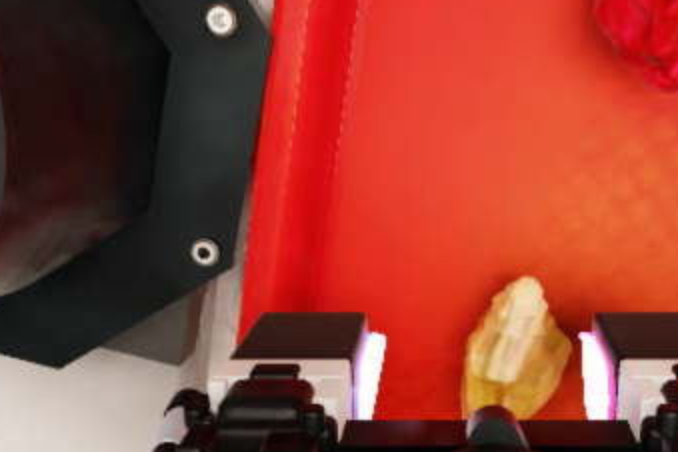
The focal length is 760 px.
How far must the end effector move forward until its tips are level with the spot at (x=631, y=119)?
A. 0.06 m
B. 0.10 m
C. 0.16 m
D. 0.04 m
D.
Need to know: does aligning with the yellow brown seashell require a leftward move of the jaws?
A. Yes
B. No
B.
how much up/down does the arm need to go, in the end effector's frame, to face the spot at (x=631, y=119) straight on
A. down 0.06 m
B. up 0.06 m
B.
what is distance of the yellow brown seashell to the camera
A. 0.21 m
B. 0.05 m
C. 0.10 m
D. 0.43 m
A.
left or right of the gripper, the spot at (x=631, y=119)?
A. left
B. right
B.
